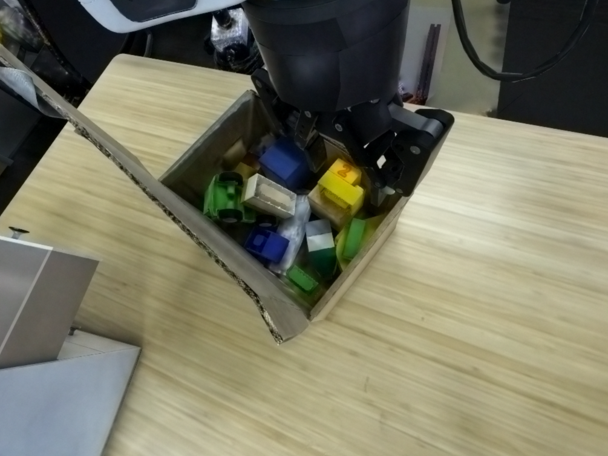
Which would the camera see as farther away: the yellow toy block at pixel (339, 194) or the green toy at pixel (226, 198)?
the green toy
Give the depth of point (161, 334) relative to the camera.
13.8 in
Distance of the white toy brick at pixel (260, 201) from the lens?
12.2 in
From the camera, how far is point (0, 270)?
11.1 in
Distance of the emergency stop box at pixel (227, 31) from the lens?
23.8 in
How far into the scene is point (424, 71), counting from the camera?
22.2 in
